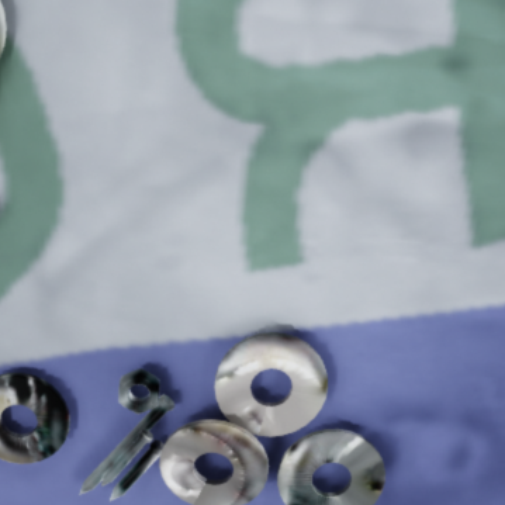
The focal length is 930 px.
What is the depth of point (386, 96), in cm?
12.0
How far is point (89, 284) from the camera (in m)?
0.132
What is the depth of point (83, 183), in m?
0.125
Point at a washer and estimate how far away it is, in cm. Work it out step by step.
Location: (235, 381)
Edge pixels: (215, 384), (327, 384)
Size in the image = 327 − 215 = 112 px
True size ≈ 1.6 cm
Distance from the camera = focal length × true size ÷ size in the image = 930 × 1.6 ÷ 112 = 13.3 cm
